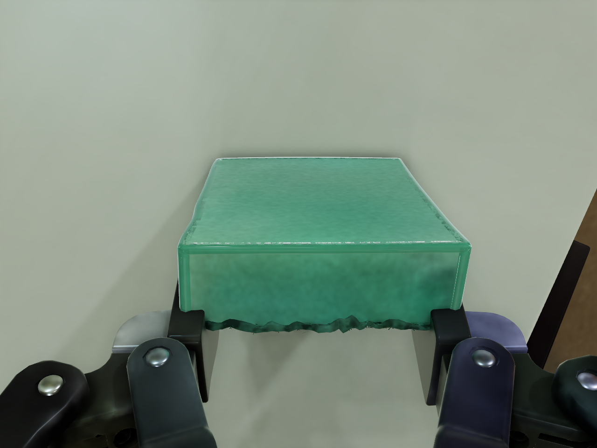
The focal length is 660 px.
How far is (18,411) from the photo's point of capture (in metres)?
0.116

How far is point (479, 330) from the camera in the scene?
13.9cm

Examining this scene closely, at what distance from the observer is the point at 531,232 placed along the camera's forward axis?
8.43 inches

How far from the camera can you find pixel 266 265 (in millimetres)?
136

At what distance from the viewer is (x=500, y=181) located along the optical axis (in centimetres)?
21.4

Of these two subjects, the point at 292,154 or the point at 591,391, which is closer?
the point at 591,391

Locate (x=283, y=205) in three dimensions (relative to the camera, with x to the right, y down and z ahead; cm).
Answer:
(-0.4, -0.5, 16.2)

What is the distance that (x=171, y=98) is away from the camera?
21.4 cm

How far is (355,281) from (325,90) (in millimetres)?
95

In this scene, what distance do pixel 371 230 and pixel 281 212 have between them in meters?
0.024

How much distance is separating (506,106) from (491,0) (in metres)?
0.035

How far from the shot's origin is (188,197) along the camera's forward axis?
21.3 centimetres

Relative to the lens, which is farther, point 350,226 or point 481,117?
point 481,117

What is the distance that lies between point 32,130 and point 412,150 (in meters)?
0.123

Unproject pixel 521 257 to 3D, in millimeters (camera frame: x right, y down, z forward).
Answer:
(72, 11, 214)

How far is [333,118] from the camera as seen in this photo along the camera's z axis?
0.704 ft

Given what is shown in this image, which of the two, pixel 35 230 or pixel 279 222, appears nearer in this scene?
pixel 279 222
